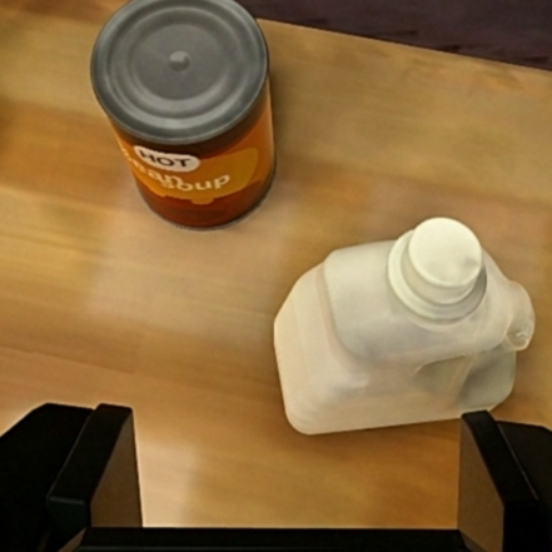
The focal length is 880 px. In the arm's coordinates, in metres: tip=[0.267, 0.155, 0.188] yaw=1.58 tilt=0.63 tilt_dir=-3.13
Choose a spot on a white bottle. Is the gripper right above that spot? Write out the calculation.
White bottle: pixel (344, 346)
Where the gripper would land: (301, 521)
Offset right in the picture ≈ 0.009 m
Offset up in the picture ≈ 0.032 m
Picture right, in the arm's axes = (cos(yaw), sin(yaw)) = (cos(1.58), sin(1.58)) = (-0.009, 1.000)
Picture up, in the arm's axes = (-sin(yaw), cos(yaw)) = (-1.000, -0.009)
Move = offset right × picture right + offset up × picture up = 0.009 × (-0.009, 1.000) + 0.032 × (-1.000, -0.009) = (-0.032, 0.009) m
Goal = tip + move = (0.267, 0.155) + (-0.032, 0.009) = (0.235, 0.164) m
Length of the move = √((-0.032)² + 0.009²) = 0.033 m
Lined up (within 0.02 m)? 0.033 ≥ 0.02, so no
